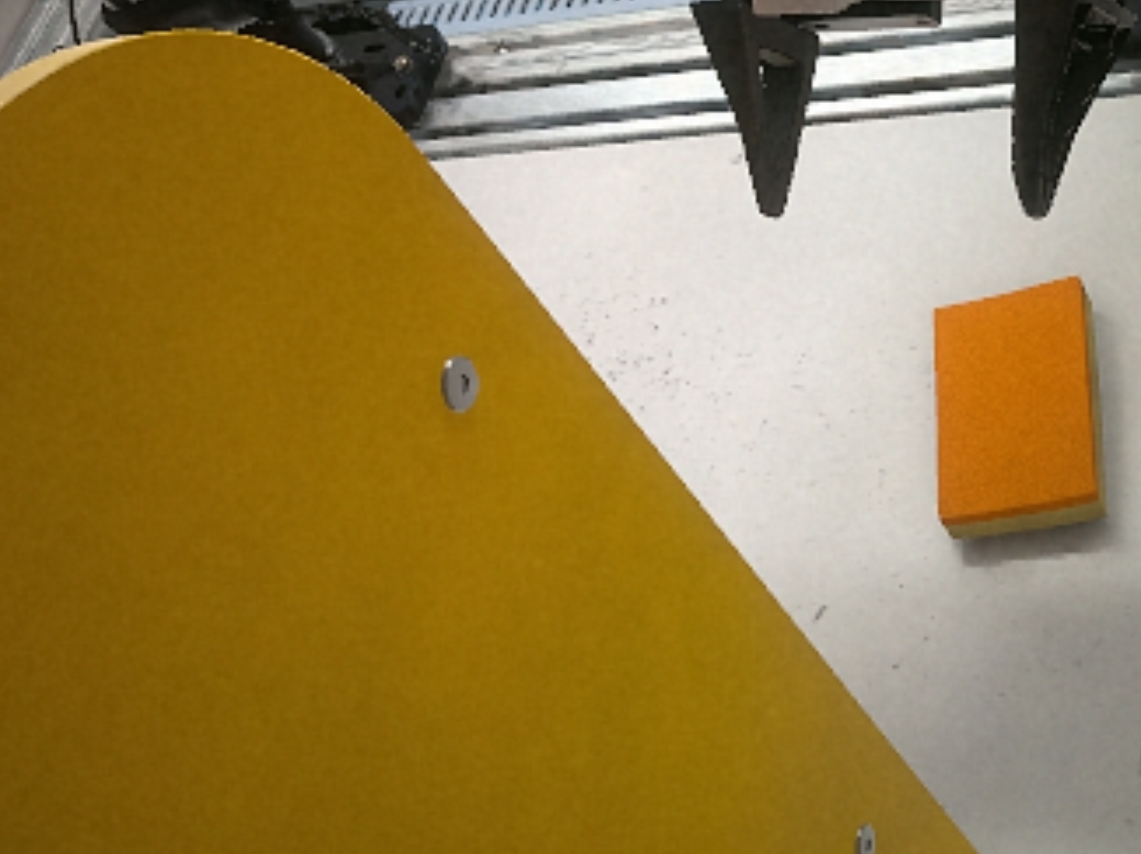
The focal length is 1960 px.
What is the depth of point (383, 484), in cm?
41.3
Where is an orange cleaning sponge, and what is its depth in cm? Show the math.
Position in the image: (999, 344)
Opposite edges: (935, 412), (1098, 403)
Apparent span = √((1098 - 935)² + (412 - 403)²) = 163 px
True span ≈ 7.1 cm
Distance from the camera = focal length × true span / apparent span = 1960 × 7.1 / 163 = 85.4 cm
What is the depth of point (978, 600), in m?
0.817
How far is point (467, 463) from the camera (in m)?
0.439
